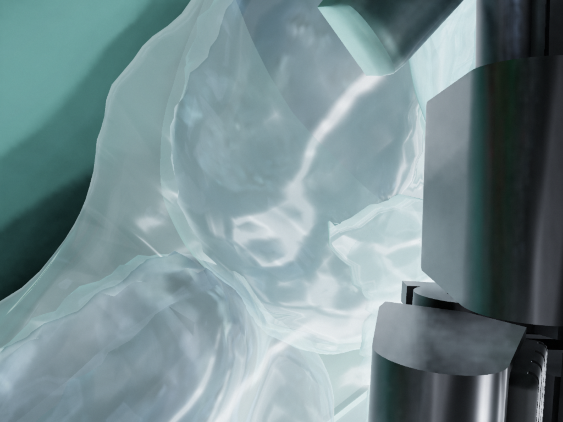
1. Quick one: depth of pixel [29, 260]? Measure in inches.
8.9 inches
2. Distance of pixel [103, 11] from the lens? Measure in inches.
6.7 inches
3. Pixel [482, 17] from pixel [33, 143], distance? Measure in inches.
6.2 inches
4. What's the depth of pixel [33, 143] in this frame? Measure in inches.
7.4 inches
